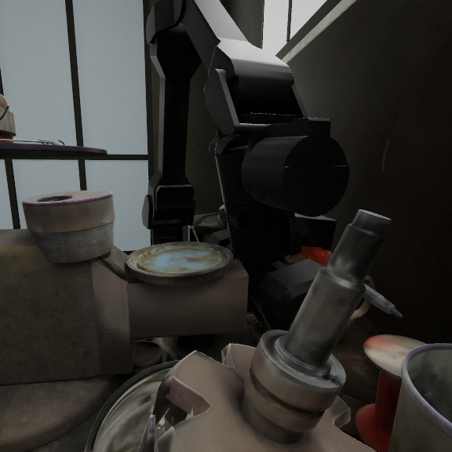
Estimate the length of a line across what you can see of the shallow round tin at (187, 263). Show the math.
Actual span ~ 8.3 cm
Endpoints: (126, 263), (229, 263)
Span in the image = 229 - 126 = 103 px
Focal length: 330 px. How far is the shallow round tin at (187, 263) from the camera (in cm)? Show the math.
Depth = focal length * actual span / span in the image = 330 * 8.3 / 103 = 26.6 cm
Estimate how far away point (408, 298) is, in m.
0.491
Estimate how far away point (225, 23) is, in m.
0.348
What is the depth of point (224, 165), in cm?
30.1
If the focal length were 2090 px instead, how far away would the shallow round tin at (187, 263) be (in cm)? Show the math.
Depth = focal length * actual span / span in the image = 2090 * 8.3 / 103 = 168.4 cm
